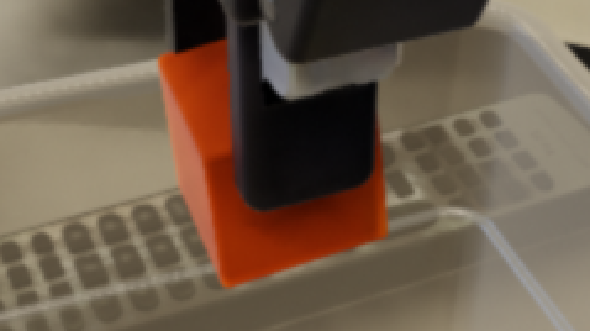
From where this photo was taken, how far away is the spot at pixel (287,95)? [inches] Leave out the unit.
8.0

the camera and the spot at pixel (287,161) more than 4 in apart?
Yes.

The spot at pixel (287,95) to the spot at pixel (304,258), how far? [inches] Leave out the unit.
2.0

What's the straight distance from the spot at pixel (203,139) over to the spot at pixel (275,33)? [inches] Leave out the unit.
1.9

